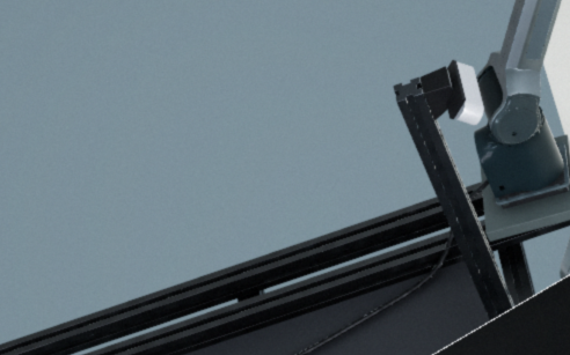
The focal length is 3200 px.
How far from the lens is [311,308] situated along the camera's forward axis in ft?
13.199

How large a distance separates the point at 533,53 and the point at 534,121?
87mm

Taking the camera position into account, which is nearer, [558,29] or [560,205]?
[560,205]

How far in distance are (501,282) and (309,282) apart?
0.433m

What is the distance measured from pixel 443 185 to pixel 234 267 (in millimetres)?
599

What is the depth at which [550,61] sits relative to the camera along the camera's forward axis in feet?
13.815

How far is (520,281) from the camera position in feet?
12.944

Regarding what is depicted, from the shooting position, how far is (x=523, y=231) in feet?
12.987

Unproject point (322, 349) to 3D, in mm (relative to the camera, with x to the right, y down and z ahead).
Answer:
(47, 213, 3961)

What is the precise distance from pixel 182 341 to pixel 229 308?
0.073 m

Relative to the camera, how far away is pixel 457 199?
3572 mm

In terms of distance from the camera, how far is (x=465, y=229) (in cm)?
360.0

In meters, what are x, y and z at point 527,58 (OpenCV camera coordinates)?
(0.292, -0.144, 3.848)

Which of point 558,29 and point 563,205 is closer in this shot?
point 563,205

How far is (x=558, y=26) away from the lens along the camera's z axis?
4.261m

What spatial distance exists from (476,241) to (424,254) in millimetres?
386

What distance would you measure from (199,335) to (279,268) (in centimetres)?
13.6

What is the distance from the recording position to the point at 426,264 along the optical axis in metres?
4.004

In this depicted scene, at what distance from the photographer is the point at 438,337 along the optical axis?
390.6 centimetres

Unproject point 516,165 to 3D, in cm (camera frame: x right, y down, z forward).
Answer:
(28.4, -1.4, 393.4)
